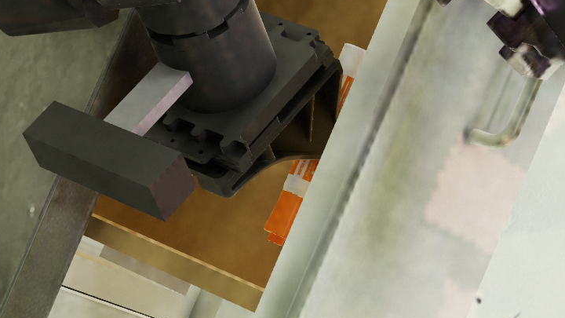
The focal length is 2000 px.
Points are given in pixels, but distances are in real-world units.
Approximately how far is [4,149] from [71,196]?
0.160 ft

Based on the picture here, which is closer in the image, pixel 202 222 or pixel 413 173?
pixel 413 173

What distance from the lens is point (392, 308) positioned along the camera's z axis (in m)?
1.079

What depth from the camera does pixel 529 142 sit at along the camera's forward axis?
1135 millimetres

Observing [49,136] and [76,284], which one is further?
[76,284]

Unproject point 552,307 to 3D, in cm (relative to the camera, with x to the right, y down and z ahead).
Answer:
(21.0, 11.5, 154.9)

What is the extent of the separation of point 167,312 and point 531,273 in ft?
1.246

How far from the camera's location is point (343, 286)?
3.407 ft

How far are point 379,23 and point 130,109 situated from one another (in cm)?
13.6

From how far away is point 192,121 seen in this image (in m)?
1.027

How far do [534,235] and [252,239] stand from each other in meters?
0.372

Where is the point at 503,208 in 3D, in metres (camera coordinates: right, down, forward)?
(0.125, 0.028, 1.134)

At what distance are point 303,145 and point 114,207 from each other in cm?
19.9

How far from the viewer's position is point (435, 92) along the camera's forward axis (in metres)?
1.050

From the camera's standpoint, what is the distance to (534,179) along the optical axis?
1473mm

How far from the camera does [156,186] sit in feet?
3.148

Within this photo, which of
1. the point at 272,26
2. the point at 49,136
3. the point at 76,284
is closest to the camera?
the point at 49,136

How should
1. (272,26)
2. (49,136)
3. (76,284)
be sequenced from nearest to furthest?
(49,136) < (272,26) < (76,284)

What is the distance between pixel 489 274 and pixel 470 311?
0.100 ft

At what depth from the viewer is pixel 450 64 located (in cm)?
105.4

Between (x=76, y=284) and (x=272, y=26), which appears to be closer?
(x=272, y=26)

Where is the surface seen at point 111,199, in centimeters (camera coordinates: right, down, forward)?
(-10.7, 2.6, 125.5)

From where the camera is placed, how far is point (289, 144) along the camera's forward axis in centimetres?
108.4
